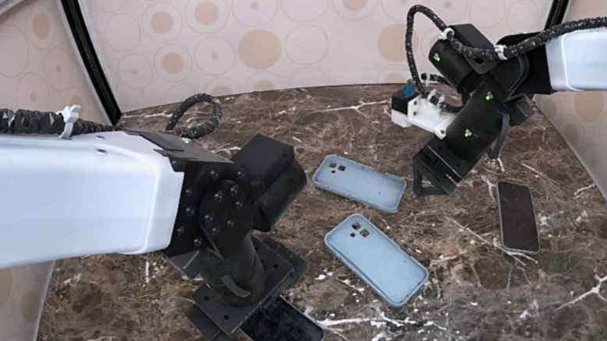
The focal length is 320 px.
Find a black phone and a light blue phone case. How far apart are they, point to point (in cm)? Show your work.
Black phone: at (515, 194), depth ≈ 53.2 cm
Light blue phone case: at (389, 195), depth ≈ 53.3 cm
Offset across the image ≈ 23.4 cm
Depth offset = 53.3 − 53.2 = 0.1 cm
Straight-line distance = √(offset across the image² + depth offset²) = √(23.4² + 0.1²) = 23.4 cm
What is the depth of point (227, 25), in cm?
63.2
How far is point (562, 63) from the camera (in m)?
0.22
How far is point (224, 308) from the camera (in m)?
0.29
